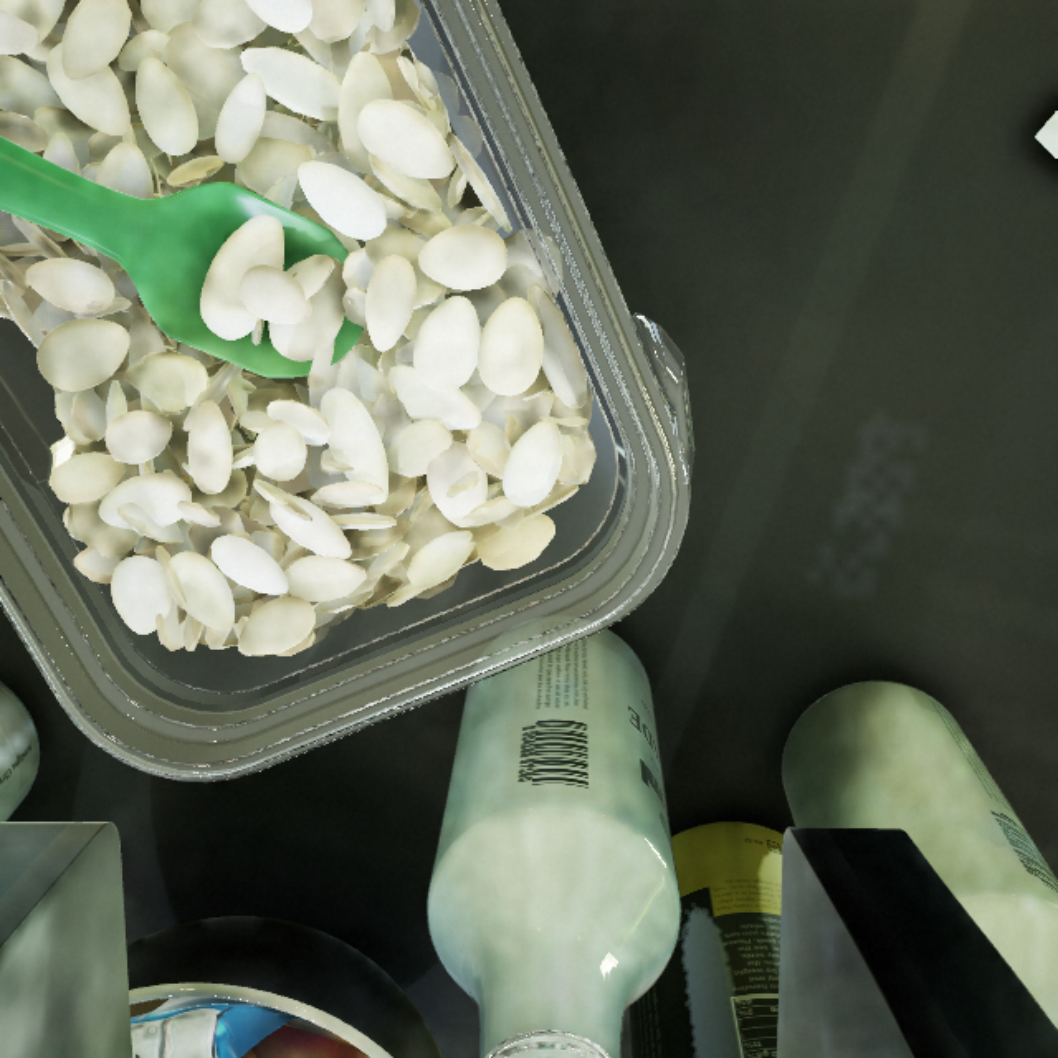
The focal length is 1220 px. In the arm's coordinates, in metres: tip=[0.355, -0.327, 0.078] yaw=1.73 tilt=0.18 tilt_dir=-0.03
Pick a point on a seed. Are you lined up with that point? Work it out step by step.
Seed: pixel (212, 600)
Where the gripper would land: (533, 397)
Offset right in the picture ≈ -0.068 m
Offset up in the picture ≈ -0.043 m
Picture right, in the arm's axes = (cos(yaw), sin(yaw)) = (cos(1.73), sin(1.73)) = (-0.159, 0.987)
Picture up, in the arm's axes = (-sin(yaw), cos(yaw)) = (-0.987, -0.159)
Move = offset right × picture right + offset up × picture up = -0.068 × (-0.159, 0.987) + (-0.043) × (-0.987, -0.159) = (0.053, -0.060) m
Goal = tip + move = (0.355, -0.327) + (0.053, -0.060) = (0.408, -0.387) m
Distance to move = √(0.053² + (-0.060)²) = 0.080 m
Lined up (within 0.02 m)? 0.080 ≥ 0.02, so no
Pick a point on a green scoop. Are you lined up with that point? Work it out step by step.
Green scoop: pixel (118, 227)
Where the gripper would land: (533, 397)
Offset right in the picture ≈ -0.080 m
Offset up in the picture ≈ 0.034 m
Picture right, in the arm's axes = (cos(yaw), sin(yaw)) = (cos(1.73), sin(1.73)) = (-0.159, 0.987)
Picture up, in the arm's axes = (-sin(yaw), cos(yaw)) = (-0.987, -0.159)
Move = offset right × picture right + offset up × picture up = -0.080 × (-0.159, 0.987) + 0.034 × (-0.987, -0.159) = (-0.021, -0.084) m
Goal = tip + move = (0.355, -0.327) + (-0.021, -0.084) = (0.334, -0.411) m
Distance to move = √((-0.021)² + (-0.084)²) = 0.087 m
Lined up (within 0.02 m)? 0.087 ≥ 0.02, so no
